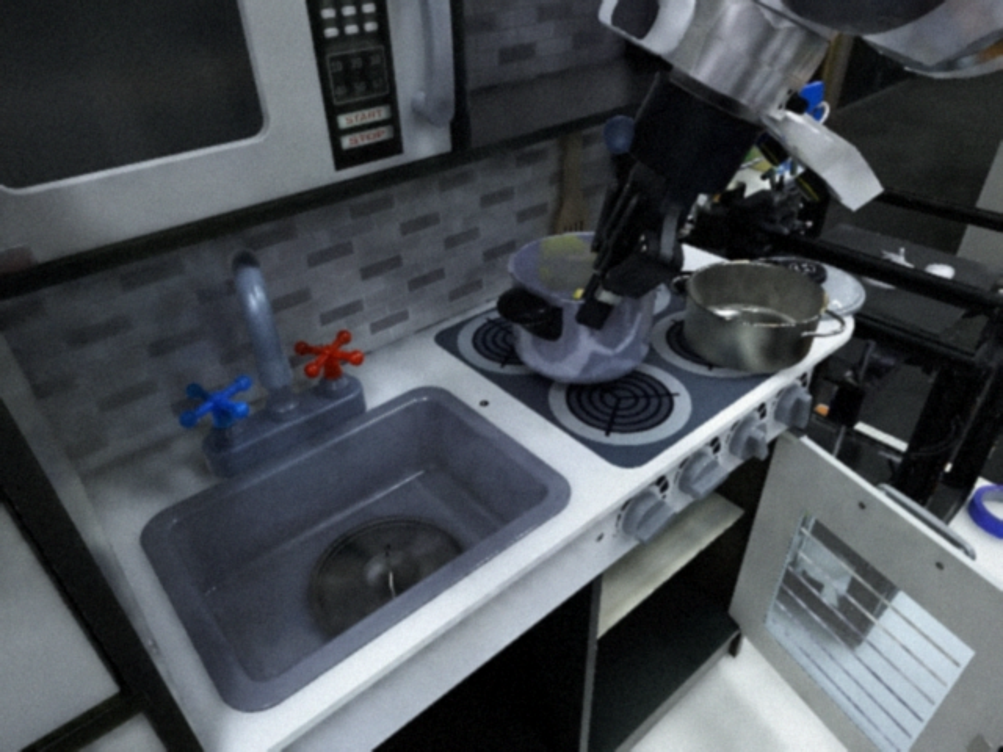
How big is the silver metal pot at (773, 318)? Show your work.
Real size: about 12.6 cm
Edges: (685, 335), (826, 292)
Size in pixels = sqrt((826 - 685)^2 + (335 - 292)^2) = 147 px
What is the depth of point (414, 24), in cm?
40.0
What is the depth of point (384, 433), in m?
0.566
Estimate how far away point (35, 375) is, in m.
0.462
